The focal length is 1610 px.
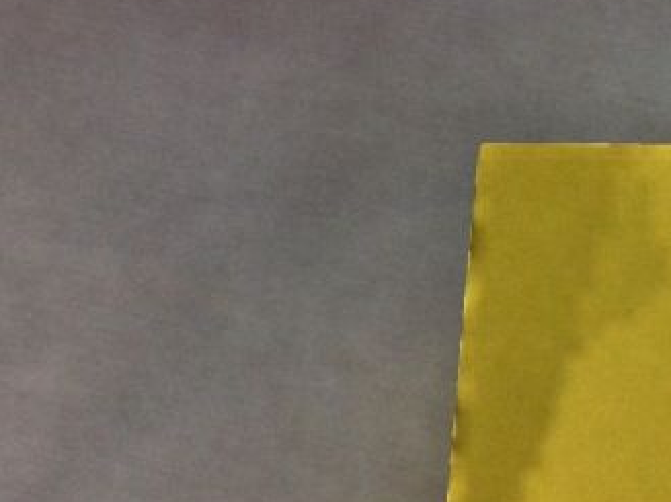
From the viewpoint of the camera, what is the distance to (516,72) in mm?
281

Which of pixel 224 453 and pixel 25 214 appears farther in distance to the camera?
pixel 25 214

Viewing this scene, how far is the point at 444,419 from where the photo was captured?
25.2 cm

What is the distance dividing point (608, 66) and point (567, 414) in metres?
0.108

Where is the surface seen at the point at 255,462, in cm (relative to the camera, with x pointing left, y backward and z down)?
(1.2, -25.4, 3.3)

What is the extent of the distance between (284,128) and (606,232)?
98mm

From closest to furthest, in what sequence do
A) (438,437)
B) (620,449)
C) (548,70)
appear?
(620,449), (438,437), (548,70)

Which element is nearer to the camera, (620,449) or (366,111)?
(620,449)

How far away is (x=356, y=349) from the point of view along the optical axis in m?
0.260

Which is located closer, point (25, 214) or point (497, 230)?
point (497, 230)

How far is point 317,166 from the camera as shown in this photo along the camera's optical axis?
27.8 cm

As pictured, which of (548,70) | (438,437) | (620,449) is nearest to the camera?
(620,449)

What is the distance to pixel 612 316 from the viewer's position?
0.191 metres

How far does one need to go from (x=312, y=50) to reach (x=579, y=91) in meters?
0.049

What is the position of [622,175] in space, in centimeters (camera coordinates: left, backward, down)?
(-3.6, -20.1, -1.0)

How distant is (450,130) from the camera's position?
0.278 metres

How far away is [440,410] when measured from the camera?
0.253 meters

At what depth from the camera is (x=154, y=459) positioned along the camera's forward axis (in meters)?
0.256

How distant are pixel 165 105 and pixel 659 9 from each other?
0.089 m

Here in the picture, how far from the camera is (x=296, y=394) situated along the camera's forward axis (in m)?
0.258

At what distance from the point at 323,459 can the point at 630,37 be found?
3.66 inches

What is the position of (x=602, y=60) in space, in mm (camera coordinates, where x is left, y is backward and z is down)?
(-47, -280, -33)
